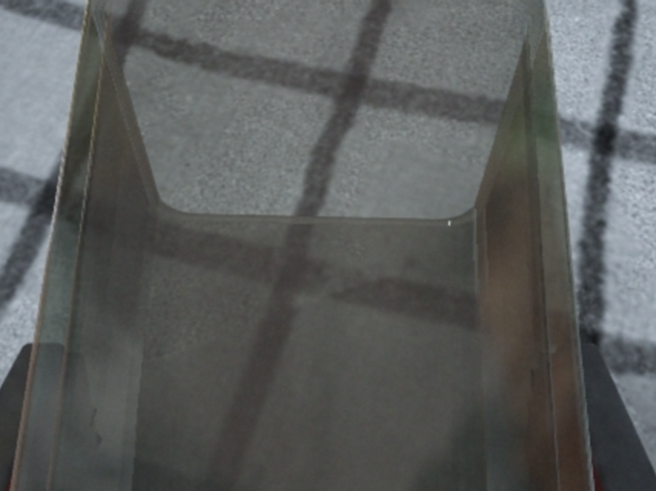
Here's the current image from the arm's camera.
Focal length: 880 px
In this picture, how far from the camera is pixel <622, 476>? I need it in cm. Roughly is fine. Spell it out.
nine centimetres
Give me the range from the camera to pixel <626, 445>. I need it in cm. Roughly is fine. Spell it out.
ten centimetres
What's the distance between pixel <642, 453> and pixel <589, 388>? I need it in cm. Roughly is fine. Spell it out.
one centimetre
How far back from the lens is pixel <642, 453>? I need it in cm. Roughly is fine. Spell it out.
nine centimetres
What depth does the camera see pixel <646, 477> at? I need it in cm. Roughly is fine. Spell it out.
nine centimetres
What's the distance from my viewpoint to pixel <589, 388>? I need it in cm. Roughly is fine. Spell it out.
ten centimetres
Find the depth of pixel <622, 431>. I need it in cm. Roughly is fine. Spell it out.
ten centimetres
